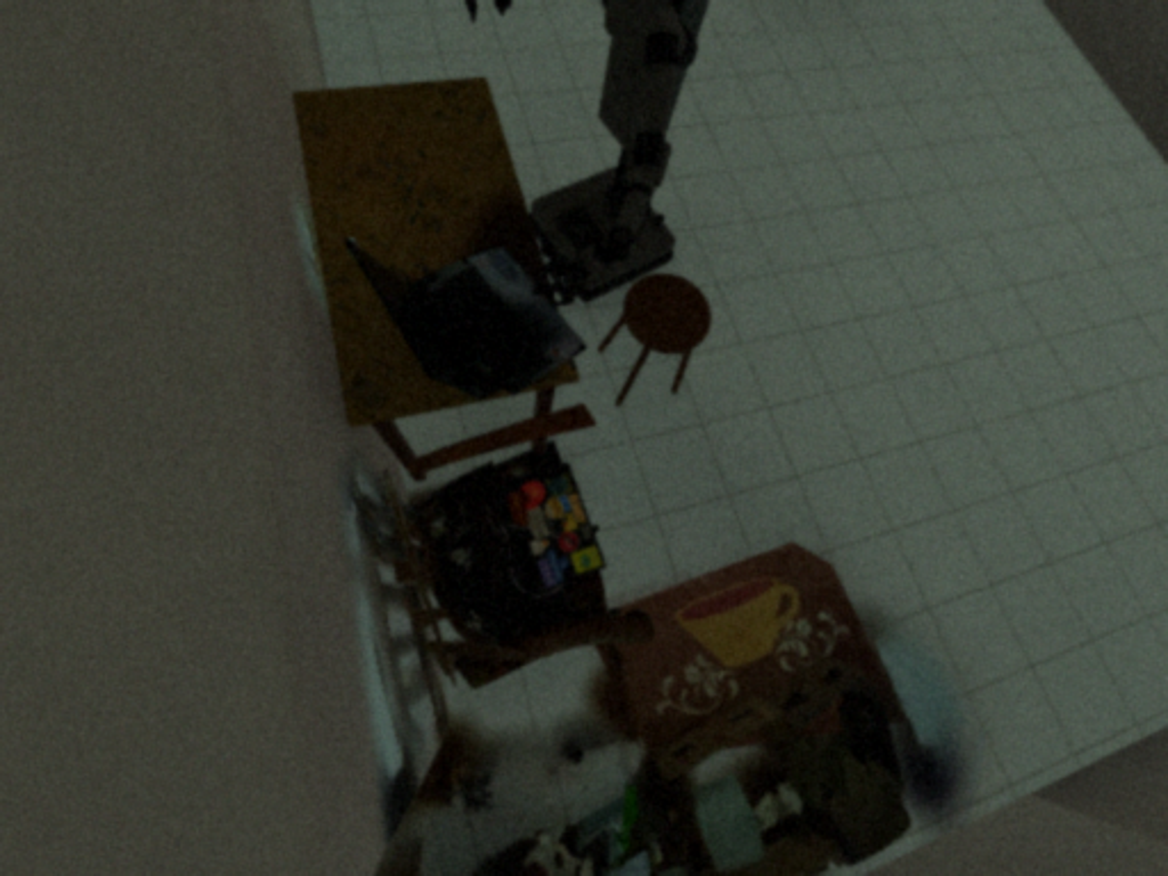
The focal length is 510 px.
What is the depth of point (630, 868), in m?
1.337
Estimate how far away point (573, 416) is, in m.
1.389
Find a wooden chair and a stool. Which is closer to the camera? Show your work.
Wooden chair: at (482, 662), depth ~ 107.8 cm
Stool: at (660, 327), depth ~ 169.2 cm
Compare the depths: 107.8 < 169.2
Closer: wooden chair
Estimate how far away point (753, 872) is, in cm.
145.0
